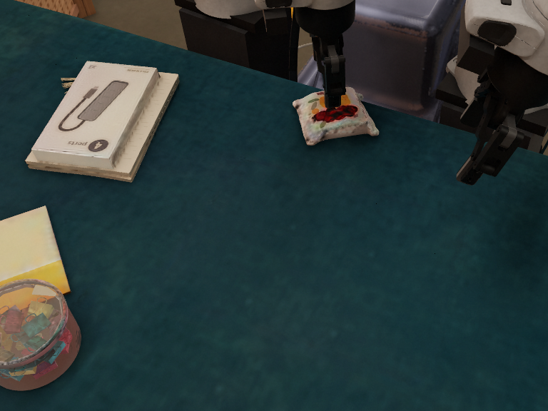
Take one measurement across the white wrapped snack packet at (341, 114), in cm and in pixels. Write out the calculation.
Physical size ~ 9.8 cm
Endpoints: (299, 121), (366, 110)
Size in pixels = sqrt((366 - 299)**2 + (121 - 110)**2) = 68 px
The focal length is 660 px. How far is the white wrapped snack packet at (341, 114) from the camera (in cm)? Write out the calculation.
Depth = focal length * physical size / size in pixels = 660 * 9.8 / 68 = 95.1 cm
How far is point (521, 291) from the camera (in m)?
0.787
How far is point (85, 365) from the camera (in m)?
0.729
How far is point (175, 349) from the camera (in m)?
0.740
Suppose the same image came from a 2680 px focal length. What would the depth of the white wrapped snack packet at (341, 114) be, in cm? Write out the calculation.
Depth = focal length * physical size / size in pixels = 2680 * 9.8 / 68 = 386.2 cm
